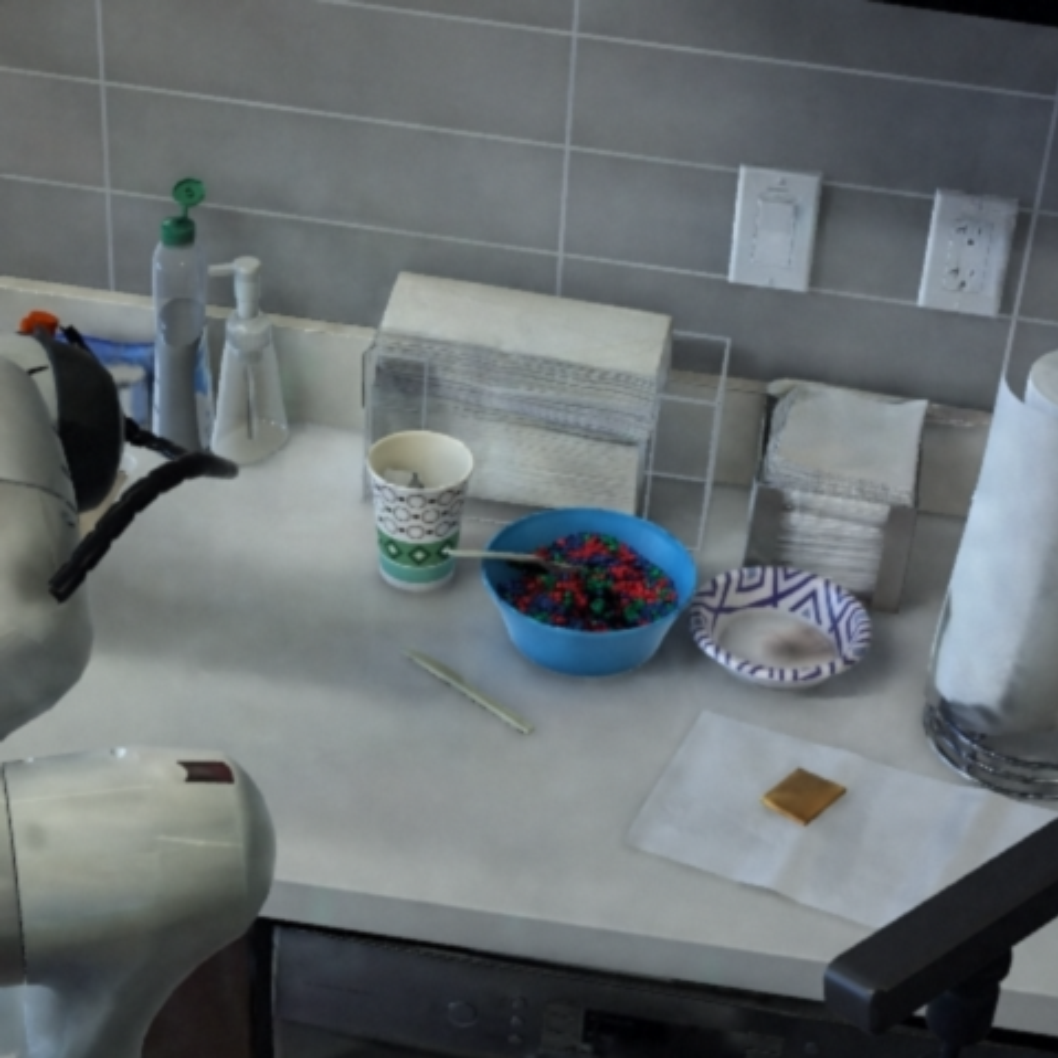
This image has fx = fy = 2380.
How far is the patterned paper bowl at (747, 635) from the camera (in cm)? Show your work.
True span ≈ 15.1 cm
Edges: (689, 628), (872, 628)
Span in pixels = 872 − 689 = 183 px
Depth = focal length × true span / span in pixels = 2380 × 15.1 / 183 = 196.4 cm
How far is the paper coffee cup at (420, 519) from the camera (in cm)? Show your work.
True span ≈ 13.4 cm
Edges: (420, 431), (420, 591)
Span in pixels = 591 − 431 = 160 px
Depth = focal length × true span / span in pixels = 2380 × 13.4 / 160 = 199.3 cm
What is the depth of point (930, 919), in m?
1.140
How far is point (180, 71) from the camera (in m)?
2.015
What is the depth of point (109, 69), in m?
2.021
